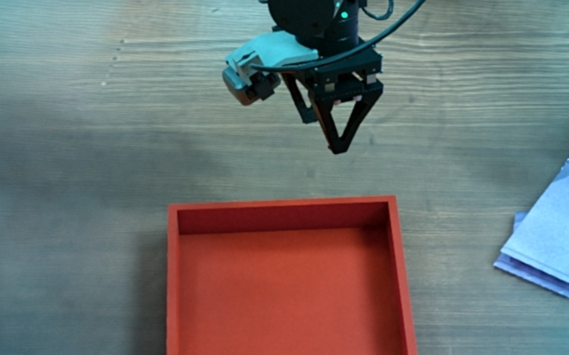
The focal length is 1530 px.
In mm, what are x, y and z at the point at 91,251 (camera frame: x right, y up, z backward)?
(-184, -70, -1450)

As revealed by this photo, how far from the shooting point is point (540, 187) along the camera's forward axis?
150.3cm

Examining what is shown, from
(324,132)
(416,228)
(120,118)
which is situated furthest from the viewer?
(120,118)

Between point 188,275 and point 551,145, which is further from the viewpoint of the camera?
point 551,145

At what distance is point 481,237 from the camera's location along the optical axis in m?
1.457

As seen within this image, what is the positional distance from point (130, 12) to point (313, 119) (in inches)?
13.95

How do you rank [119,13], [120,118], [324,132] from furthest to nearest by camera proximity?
[119,13]
[120,118]
[324,132]

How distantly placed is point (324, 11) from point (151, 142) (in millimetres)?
368

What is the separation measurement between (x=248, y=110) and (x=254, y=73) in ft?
0.870

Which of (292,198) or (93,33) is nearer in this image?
(292,198)

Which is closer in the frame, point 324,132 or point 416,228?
point 324,132

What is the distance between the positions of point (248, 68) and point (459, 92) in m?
0.361

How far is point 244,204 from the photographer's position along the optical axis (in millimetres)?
1436

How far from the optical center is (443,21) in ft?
5.531

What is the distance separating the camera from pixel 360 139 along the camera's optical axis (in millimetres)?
1554

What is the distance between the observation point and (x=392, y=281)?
55.63 inches

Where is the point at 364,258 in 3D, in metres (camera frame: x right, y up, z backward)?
(0.076, -0.076, -1.433)

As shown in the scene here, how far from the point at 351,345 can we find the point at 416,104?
332mm

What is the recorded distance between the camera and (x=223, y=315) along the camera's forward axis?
138.7 centimetres

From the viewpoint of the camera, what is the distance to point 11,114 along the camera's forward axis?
1.586 m

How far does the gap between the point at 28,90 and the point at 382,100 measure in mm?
374

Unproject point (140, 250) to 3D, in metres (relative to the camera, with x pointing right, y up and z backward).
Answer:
(-0.136, -0.070, -1.450)

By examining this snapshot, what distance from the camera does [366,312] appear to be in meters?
1.387
